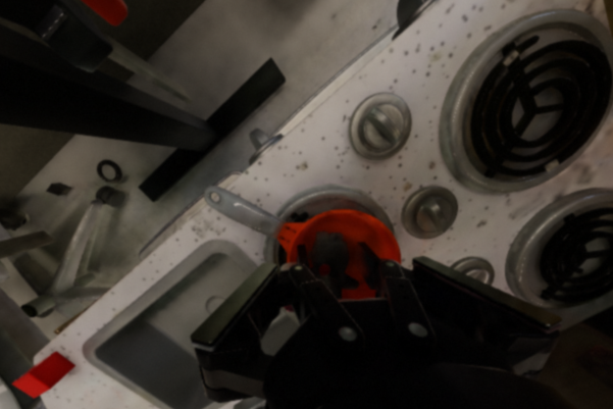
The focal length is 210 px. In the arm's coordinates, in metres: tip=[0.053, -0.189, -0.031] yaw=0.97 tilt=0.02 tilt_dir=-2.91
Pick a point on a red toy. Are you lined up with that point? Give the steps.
Red toy: pixel (46, 372)
Where the gripper would land: (328, 246)
Error right in the image: about -0.321 m
Error up in the image: about -0.149 m
Image right, in the arm's axes = (cos(yaw), sin(yaw)) = (cos(0.97), sin(0.97)) = (0.565, 0.825)
Image up, in the arm's axes = (-sin(yaw), cos(yaw)) = (-0.825, 0.565)
Move = error right * image right + error up * image up = -0.321 * (0.565, 0.825) + (-0.149) * (-0.825, 0.565) = (-0.058, -0.349) m
Target = tip + move = (0.053, -0.189) + (-0.058, -0.349) = (-0.005, -0.538) m
Length of the move = sqrt((-0.058)^2 + (-0.349)^2) = 0.354 m
Lined up (within 0.02 m)? 0.354 >= 0.02, so no
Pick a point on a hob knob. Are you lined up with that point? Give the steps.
Hob knob: pixel (430, 208)
Where the gripper would land: (328, 246)
Error right in the image: about 0.093 m
Error up in the image: about 0.031 m
Image right, in the arm's axes = (cos(yaw), sin(yaw)) = (cos(0.97), sin(0.97)) = (0.565, 0.825)
Image up, in the arm's axes = (-sin(yaw), cos(yaw)) = (-0.825, 0.565)
Move = error right * image right + error up * image up = 0.093 * (0.565, 0.825) + 0.031 * (-0.825, 0.565) = (0.027, 0.094) m
Target = tip + move = (0.053, -0.189) + (0.027, 0.094) = (0.080, -0.095) m
Length of the move = sqrt(0.027^2 + 0.094^2) = 0.098 m
Lined up (within 0.02 m)? 0.098 >= 0.02, so no
